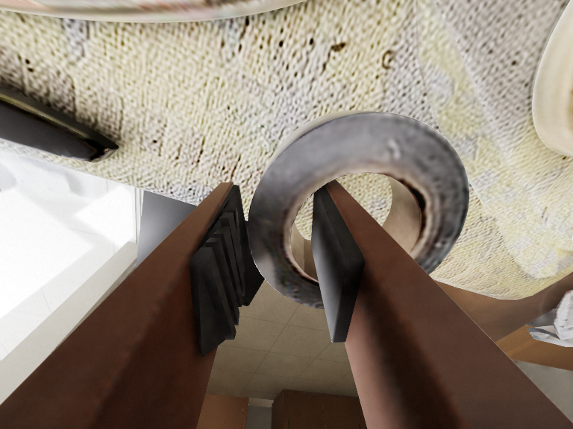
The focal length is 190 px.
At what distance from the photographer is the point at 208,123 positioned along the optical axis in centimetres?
9.6

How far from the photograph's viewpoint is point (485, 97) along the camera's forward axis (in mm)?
94

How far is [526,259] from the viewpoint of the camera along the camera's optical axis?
15.3 cm

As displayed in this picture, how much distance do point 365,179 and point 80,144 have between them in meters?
0.145

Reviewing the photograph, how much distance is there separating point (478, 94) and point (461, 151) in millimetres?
27

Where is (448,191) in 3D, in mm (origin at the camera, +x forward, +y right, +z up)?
(54, 46, 6)

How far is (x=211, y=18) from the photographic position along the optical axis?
72mm

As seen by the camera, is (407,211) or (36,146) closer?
(407,211)

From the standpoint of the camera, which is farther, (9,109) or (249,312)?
(249,312)

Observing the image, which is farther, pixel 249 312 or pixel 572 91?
pixel 249 312

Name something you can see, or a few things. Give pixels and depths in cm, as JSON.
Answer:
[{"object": "black handled knife", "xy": [51, 138], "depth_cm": 8.8}, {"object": "grey tape roll", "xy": [407, 153], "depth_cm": 5.0}]

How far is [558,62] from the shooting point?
3.19 inches

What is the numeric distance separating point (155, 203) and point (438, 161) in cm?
69.7

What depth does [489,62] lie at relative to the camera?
3.41 inches

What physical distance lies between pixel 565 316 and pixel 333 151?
64.5 cm

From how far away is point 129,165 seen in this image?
0.106m

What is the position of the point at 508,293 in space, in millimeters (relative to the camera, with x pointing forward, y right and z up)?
(175, 201, -71)

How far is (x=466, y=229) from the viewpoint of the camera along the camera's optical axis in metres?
0.136
